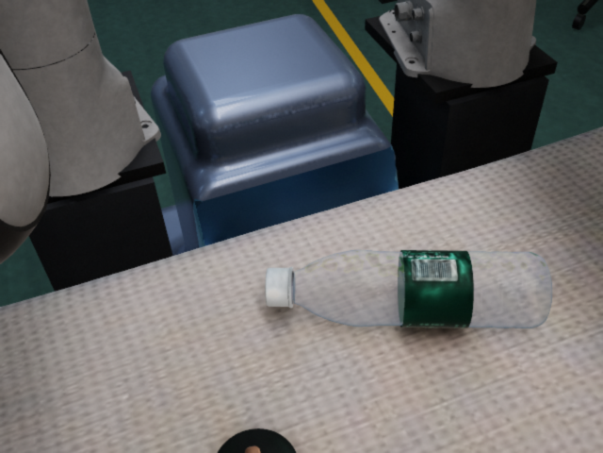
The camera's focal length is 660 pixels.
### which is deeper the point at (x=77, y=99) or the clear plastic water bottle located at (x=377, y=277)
point at (x=77, y=99)

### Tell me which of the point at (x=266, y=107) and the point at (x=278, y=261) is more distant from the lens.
point at (x=266, y=107)

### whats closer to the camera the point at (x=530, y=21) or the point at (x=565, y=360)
point at (x=565, y=360)

